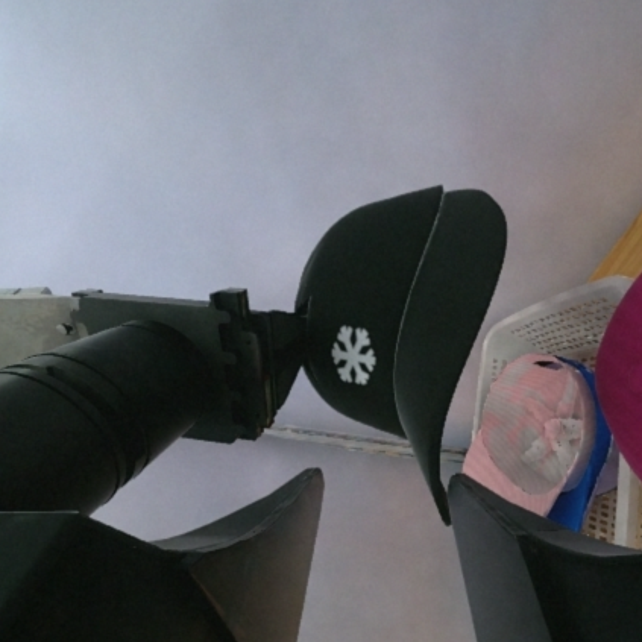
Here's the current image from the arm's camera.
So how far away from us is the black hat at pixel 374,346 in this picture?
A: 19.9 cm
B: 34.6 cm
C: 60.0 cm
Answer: A
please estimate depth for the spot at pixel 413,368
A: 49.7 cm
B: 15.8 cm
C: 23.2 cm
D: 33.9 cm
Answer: B
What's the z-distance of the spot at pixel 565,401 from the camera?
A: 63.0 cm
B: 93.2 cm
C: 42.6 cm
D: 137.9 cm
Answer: C
